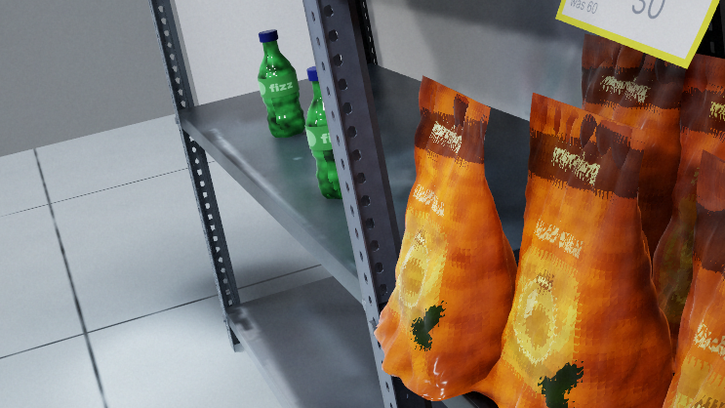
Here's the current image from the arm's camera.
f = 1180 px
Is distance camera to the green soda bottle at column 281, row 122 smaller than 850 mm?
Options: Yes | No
No
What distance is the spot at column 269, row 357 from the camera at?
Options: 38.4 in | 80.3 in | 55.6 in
80.3 in
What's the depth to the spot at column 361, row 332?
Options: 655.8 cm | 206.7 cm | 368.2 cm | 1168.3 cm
206.7 cm
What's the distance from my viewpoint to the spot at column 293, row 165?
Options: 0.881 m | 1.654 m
1.654 m
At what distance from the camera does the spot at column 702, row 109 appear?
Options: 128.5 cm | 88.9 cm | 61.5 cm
88.9 cm
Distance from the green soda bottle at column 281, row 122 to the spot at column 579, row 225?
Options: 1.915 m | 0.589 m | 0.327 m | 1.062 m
1.062 m
